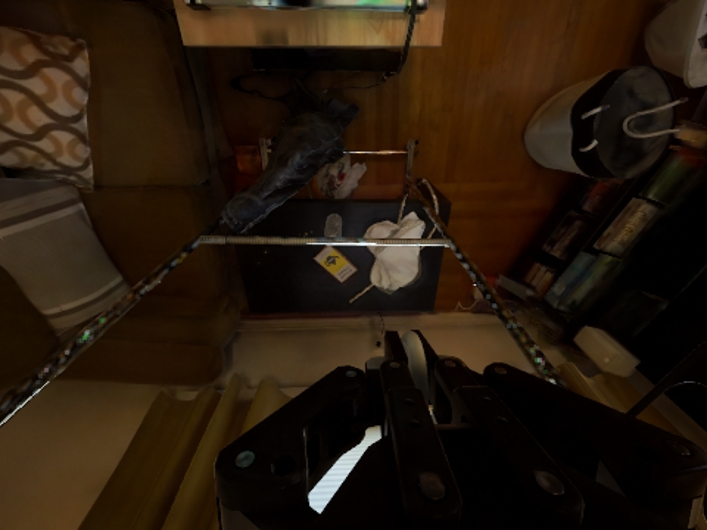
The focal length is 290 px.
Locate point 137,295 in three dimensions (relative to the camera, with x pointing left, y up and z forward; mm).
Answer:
(406, -57, 551)

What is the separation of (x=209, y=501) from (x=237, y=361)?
30.52 inches

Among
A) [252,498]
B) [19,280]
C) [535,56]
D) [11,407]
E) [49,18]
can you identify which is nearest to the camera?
[252,498]

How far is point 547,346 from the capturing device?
1.697 meters

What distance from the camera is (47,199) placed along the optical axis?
103.2 cm

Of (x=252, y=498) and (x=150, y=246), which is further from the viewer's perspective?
(x=150, y=246)

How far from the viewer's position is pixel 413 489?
0.060 meters

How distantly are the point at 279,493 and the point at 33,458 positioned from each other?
191.0 cm

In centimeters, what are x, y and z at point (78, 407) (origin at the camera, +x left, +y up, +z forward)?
(133.7, -69.3, 143.2)

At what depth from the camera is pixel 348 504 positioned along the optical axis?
0.210ft

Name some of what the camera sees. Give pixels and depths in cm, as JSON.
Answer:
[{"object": "fabric laundry basket", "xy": [572, 133], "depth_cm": 115.5}, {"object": "dark cloth", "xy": [301, 155], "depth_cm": 74.6}, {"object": "grey striped pillow", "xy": [62, 265], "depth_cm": 111.1}]

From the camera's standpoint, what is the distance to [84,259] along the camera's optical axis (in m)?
1.176

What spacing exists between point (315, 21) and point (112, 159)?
0.931 m

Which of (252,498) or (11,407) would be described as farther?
(11,407)

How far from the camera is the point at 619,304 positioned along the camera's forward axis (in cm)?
128.9

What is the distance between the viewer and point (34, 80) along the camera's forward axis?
831 mm

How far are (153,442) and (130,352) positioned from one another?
378 mm

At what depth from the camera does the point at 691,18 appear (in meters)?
1.075
